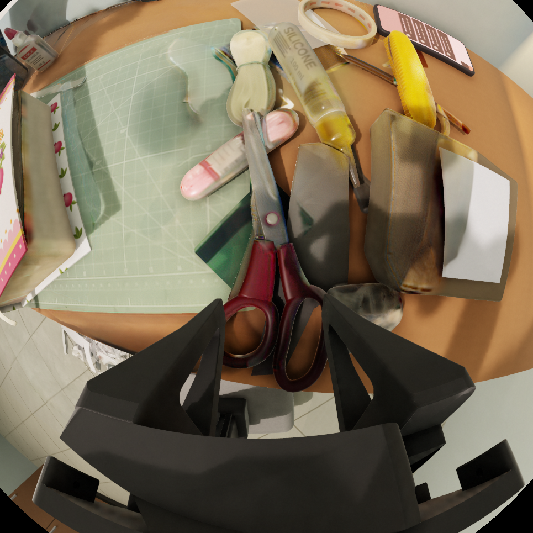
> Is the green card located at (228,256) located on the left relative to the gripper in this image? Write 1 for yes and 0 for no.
1
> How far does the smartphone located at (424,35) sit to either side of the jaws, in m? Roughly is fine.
0.19 to the right
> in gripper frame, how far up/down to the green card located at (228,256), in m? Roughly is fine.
0.01 down
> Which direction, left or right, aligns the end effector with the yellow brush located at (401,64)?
right
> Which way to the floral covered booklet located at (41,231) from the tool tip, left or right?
left
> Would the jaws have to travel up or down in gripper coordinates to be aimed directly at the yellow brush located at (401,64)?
up
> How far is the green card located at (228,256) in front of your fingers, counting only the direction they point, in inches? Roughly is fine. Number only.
3
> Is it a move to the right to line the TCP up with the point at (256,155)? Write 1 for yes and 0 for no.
0
